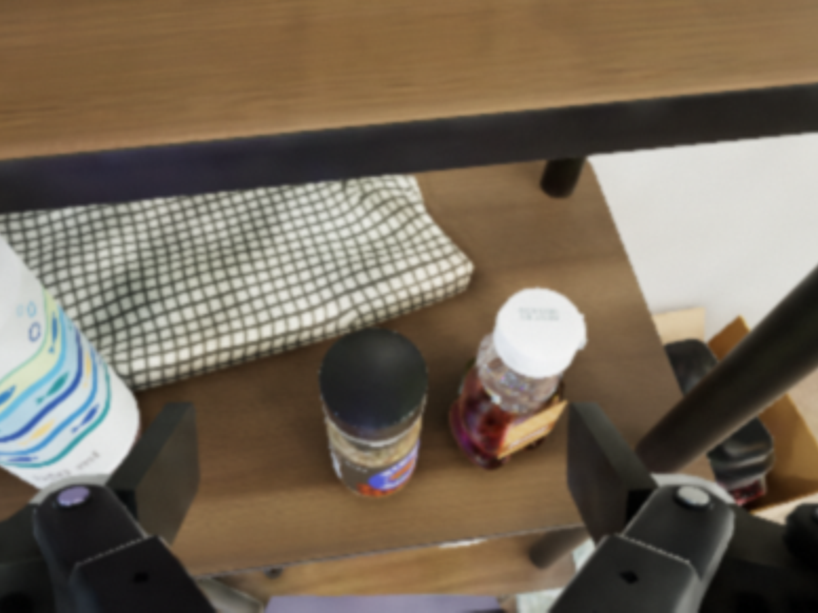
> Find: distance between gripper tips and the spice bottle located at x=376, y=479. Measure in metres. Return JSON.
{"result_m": 0.222}
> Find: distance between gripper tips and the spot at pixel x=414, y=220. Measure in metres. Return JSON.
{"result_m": 0.355}
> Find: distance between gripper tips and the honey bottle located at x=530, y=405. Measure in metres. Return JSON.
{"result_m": 0.210}
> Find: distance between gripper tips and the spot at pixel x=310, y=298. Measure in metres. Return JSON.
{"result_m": 0.313}
